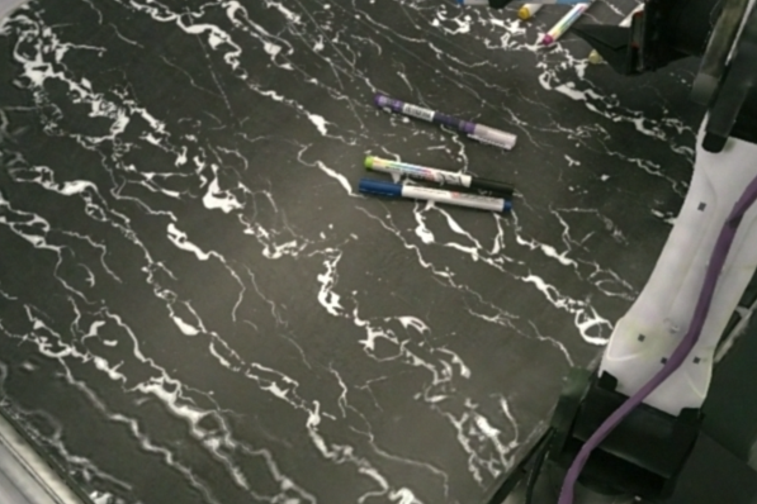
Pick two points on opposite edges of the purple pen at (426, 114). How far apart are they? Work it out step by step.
True size ≈ 10.2 cm
Edge pixels: (375, 99), (474, 129)
Size in pixels = √((474 - 375)² + (129 - 99)²) = 103 px
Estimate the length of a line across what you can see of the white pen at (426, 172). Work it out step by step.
True size ≈ 10.0 cm
Edge pixels: (365, 161), (470, 181)
Size in pixels = √((470 - 365)² + (181 - 161)²) = 107 px
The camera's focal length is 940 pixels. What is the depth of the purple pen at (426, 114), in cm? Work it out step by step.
Distance = focal length × true size / size in pixels = 940 × 10.2 / 103 = 93.1 cm
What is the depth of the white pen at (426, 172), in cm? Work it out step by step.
Distance = focal length × true size / size in pixels = 940 × 10.0 / 107 = 87.9 cm
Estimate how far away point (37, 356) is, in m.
0.805
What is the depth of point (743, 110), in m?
0.480
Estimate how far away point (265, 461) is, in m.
0.748
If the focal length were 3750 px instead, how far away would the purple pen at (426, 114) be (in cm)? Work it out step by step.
Distance = focal length × true size / size in pixels = 3750 × 10.2 / 103 = 371.4 cm
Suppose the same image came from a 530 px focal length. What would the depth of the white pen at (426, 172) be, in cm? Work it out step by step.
Distance = focal length × true size / size in pixels = 530 × 10.0 / 107 = 49.5 cm
